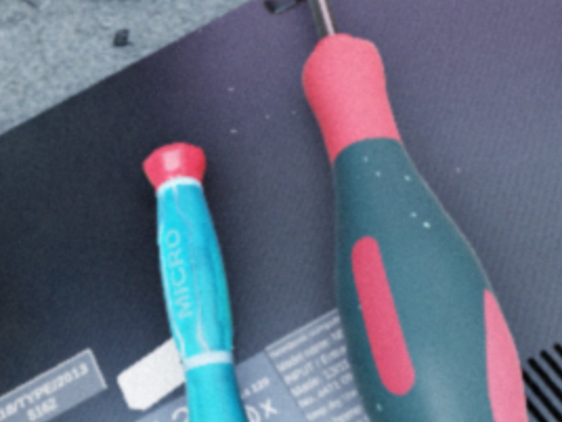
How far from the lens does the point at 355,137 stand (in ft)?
0.457

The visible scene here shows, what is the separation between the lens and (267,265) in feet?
0.469

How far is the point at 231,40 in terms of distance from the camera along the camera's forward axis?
0.588 feet

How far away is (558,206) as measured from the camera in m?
0.149

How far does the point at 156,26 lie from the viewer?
212mm

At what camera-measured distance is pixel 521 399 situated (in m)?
0.107

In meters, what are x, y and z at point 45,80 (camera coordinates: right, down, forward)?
(-0.089, -0.048, 0.202)

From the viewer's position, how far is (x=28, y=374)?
130 millimetres

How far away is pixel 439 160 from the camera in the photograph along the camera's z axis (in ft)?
0.512

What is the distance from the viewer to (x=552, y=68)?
0.553 ft
